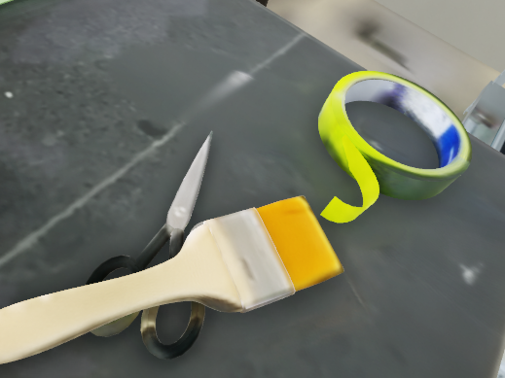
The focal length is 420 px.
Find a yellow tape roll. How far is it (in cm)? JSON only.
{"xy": [456, 138], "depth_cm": 27.0}
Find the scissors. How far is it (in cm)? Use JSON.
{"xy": [180, 206], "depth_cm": 21.3}
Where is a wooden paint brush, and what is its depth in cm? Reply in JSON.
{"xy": [291, 259], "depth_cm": 19.4}
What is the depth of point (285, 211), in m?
0.207
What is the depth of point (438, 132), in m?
0.287
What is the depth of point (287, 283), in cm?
18.7
